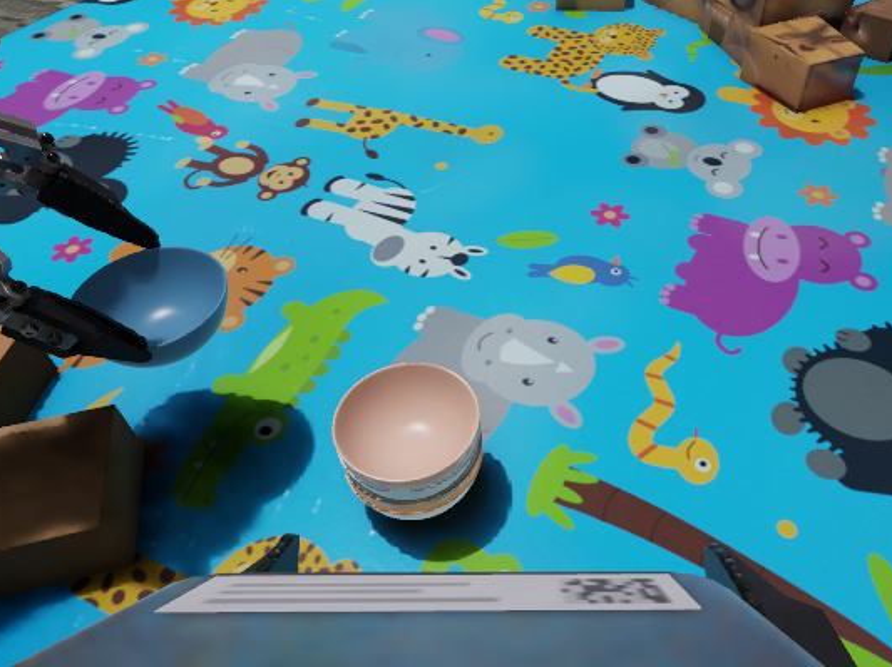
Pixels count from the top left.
Weighing the surface at (884,437) against the surface at (278,276), the one closer to the hand is the surface at (884,437).
With respect to the gripper tips, the lateral displacement of the surface at (9,463) is 28 cm to the left.
